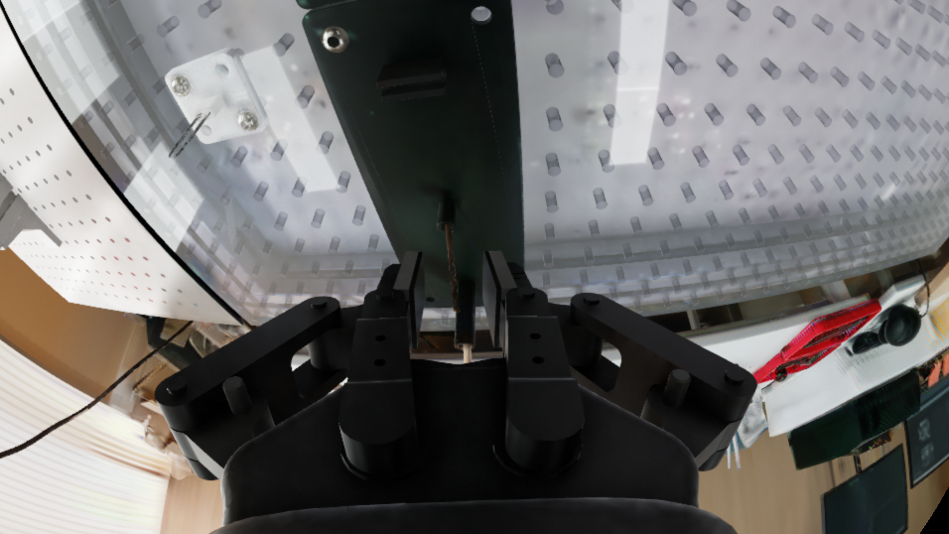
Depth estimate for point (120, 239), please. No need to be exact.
Around 0.24 m.
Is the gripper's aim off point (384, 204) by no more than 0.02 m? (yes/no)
no
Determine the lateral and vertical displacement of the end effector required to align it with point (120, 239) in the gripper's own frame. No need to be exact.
The sideways and vertical offset from the gripper's axis to point (120, 239) is 0.27 m to the left and 0.02 m down.
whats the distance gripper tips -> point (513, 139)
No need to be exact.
0.06 m in a straight line.
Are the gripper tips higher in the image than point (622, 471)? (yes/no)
Yes.
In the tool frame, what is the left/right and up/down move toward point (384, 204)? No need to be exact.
Go 0.03 m to the left and 0.02 m up.
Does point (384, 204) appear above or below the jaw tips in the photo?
In the photo, point (384, 204) is above the jaw tips.
